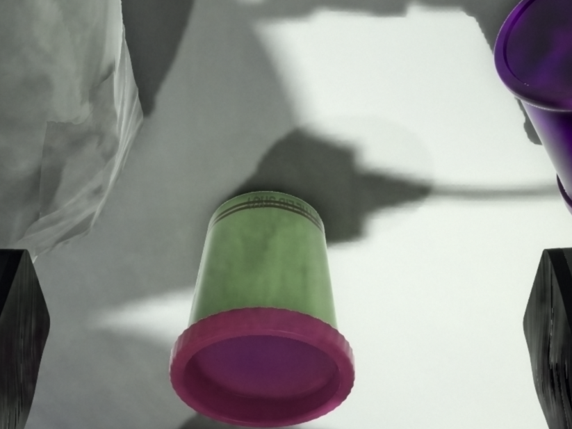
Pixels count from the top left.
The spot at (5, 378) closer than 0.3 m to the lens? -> yes
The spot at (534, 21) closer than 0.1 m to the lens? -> no
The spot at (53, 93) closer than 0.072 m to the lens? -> no
